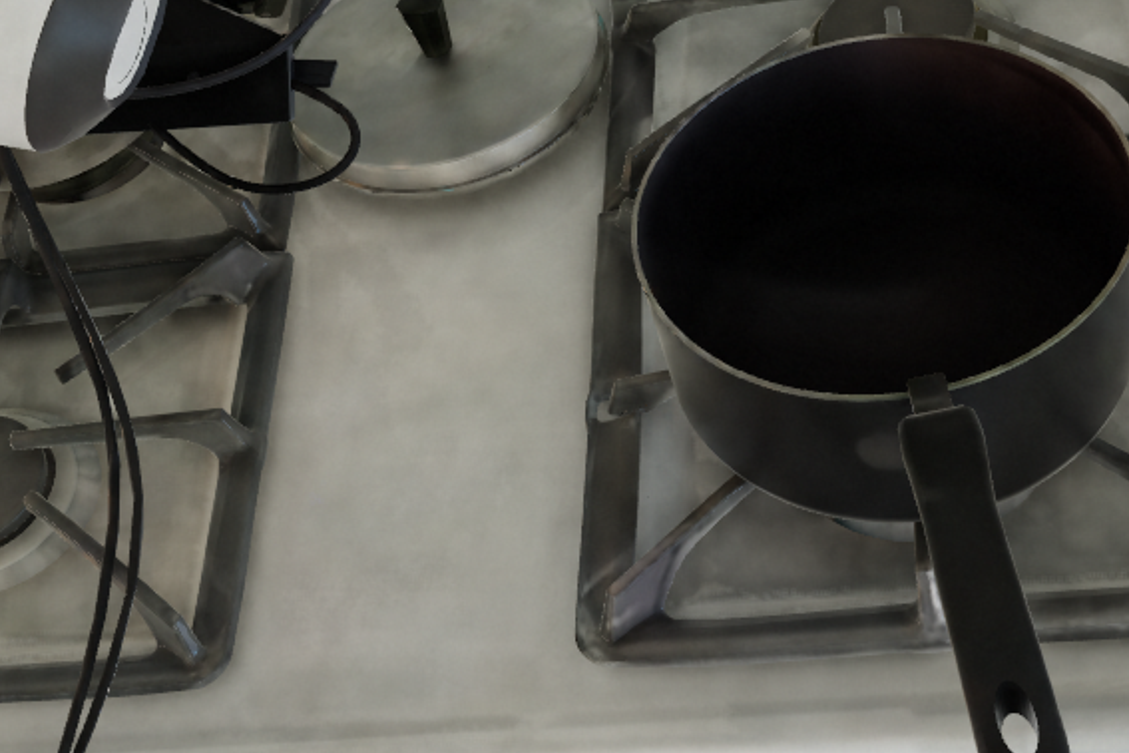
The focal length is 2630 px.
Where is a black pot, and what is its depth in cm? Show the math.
Location: (950, 303)
Edges: (677, 393), (1114, 407)
Apparent size = √((1114 − 677)² + (407 − 393)²) = 437 px
Real size ≈ 15.8 cm
Depth = focal length × real size ÷ apparent size = 2630 × 15.8 ÷ 437 = 95.1 cm
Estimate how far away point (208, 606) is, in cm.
105.6
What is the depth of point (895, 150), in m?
1.079
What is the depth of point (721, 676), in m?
0.976
